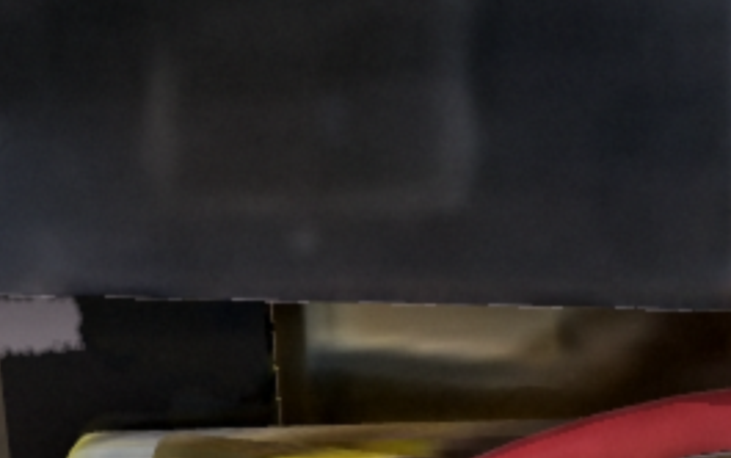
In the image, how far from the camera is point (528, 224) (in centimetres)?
13.4

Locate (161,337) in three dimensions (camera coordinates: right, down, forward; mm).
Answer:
(-18, 10, 137)

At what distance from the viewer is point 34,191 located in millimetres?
132

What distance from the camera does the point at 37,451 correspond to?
0.14 metres

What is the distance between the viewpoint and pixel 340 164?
0.13 m

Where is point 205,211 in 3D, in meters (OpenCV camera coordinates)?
(-0.014, -0.002, 0.133)

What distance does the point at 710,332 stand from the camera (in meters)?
0.14

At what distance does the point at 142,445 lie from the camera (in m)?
0.13

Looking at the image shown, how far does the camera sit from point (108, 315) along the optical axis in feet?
0.45

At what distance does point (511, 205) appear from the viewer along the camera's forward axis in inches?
5.27

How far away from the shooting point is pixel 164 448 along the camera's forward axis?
127mm

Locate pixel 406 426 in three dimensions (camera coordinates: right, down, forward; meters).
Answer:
(0.004, 0.017, 0.137)
